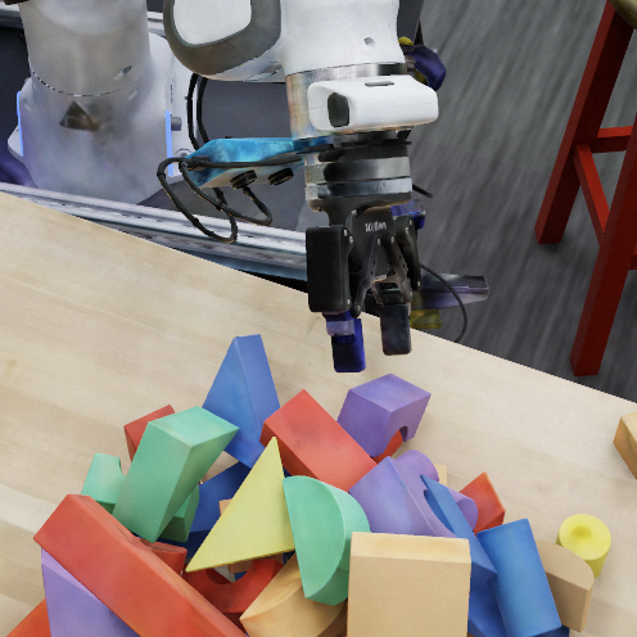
I'm trying to tell which is farther from the camera, the purple block at pixel 366,414 or the light orange block at pixel 411,582.
purple block
I'm trying to tell which is farther from the camera, the spot at 487,384 or the yellow block at pixel 244,524.
spot at 487,384
I'm trying to tell which is farther from the camera, the spot at 30,111 or the blue block at pixel 532,605.
spot at 30,111
I'm trying to tell which is farther from the camera, the spot at 260,379 or the spot at 605,367.
spot at 605,367
Tell me if the spot at 376,226 is farther away than the spot at 234,90.
No
i need the depth for the spot at 121,433
I need it in meters. Just the number.
1.200
Using depth, how far is the light orange block at pixel 411,582 from the purple block at pixel 366,414 in meters? Just the number.
0.188
